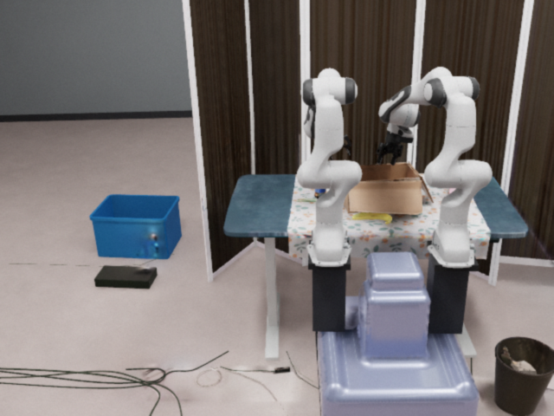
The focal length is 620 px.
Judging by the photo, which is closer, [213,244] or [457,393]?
[457,393]

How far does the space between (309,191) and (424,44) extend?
1.170m

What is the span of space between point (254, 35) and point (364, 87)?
0.718m

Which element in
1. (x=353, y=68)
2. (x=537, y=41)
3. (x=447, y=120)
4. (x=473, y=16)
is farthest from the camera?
(x=353, y=68)

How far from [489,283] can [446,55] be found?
4.521 ft

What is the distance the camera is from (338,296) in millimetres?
2609

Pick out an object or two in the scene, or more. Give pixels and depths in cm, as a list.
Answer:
- black rectangular slab (132, 275): 382.6 cm
- blue crate (141, 227): 403.3 cm
- yellow banana (388, 218): 282.3 cm
- waste bin (516, 393): 267.3 cm

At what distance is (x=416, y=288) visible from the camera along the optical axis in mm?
2425

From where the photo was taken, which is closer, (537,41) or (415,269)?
(415,269)

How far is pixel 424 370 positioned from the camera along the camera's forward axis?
8.110 ft

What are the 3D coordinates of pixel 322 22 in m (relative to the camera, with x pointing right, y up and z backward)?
(0.250, 1.020, -3.380)

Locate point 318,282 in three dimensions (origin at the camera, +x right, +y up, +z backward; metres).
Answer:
(0.173, -0.311, -2.585)

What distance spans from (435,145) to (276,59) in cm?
108.9

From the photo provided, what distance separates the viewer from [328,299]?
2.617 meters

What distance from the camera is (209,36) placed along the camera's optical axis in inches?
132.11

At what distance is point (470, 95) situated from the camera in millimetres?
2375

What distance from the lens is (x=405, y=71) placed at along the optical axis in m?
3.644

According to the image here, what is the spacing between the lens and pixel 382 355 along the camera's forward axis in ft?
8.216
